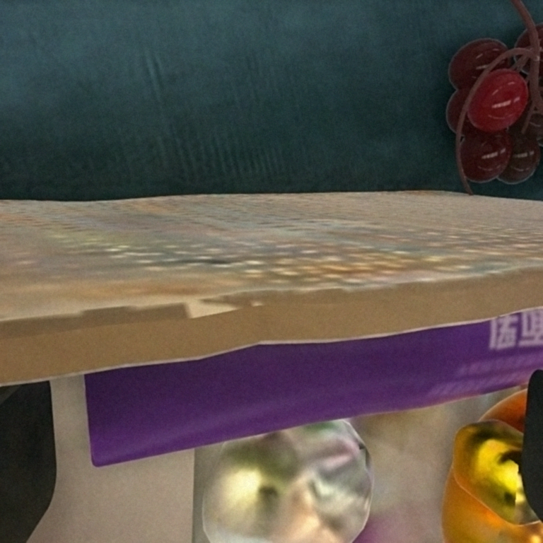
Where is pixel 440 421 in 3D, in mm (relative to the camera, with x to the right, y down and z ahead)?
(44, 39, 157)

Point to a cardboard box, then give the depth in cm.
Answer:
(279, 254), 6.8 cm

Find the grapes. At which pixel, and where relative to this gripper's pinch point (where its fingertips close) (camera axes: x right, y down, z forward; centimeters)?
(495, 99), offset (6.9, -8.0, 9.8)

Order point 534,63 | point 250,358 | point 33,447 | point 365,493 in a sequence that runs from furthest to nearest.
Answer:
point 534,63
point 365,493
point 250,358
point 33,447

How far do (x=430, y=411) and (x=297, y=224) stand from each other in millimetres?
81

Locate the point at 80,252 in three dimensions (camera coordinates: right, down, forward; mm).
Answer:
(-22, -2, 70)

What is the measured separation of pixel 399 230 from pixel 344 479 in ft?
0.21

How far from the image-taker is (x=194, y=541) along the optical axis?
14.1 cm

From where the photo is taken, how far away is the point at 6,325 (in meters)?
0.04

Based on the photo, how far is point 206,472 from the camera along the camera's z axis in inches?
5.48

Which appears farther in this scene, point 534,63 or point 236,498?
point 534,63

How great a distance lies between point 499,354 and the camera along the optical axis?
12.2cm

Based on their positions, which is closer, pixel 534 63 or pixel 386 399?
pixel 386 399

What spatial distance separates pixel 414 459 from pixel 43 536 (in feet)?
0.30

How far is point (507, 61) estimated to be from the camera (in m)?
0.21

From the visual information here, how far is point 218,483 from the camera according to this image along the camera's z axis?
0.13 metres

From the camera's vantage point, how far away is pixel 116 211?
122mm

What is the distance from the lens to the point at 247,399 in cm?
11.2

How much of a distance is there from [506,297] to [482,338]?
6.8 centimetres
